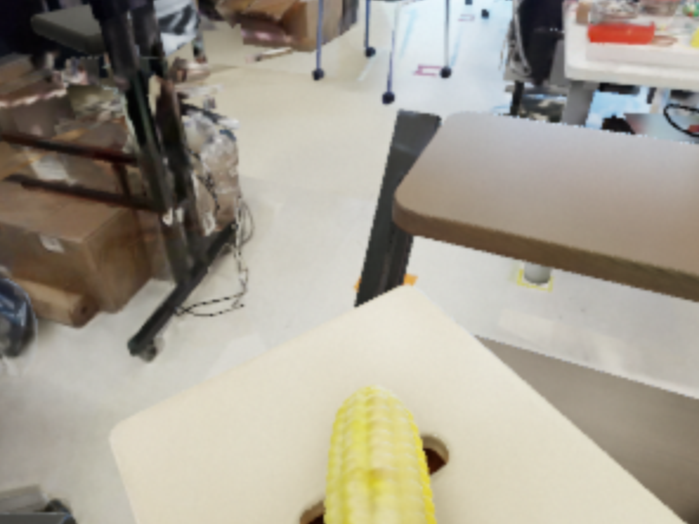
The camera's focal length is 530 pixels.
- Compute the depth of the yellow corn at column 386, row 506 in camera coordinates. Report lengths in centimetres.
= 15
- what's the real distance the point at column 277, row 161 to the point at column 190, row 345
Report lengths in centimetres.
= 95
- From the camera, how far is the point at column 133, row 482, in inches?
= 7
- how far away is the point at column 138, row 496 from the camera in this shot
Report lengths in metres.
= 0.18
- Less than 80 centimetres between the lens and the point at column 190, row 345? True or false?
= False.
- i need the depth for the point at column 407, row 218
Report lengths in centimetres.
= 29
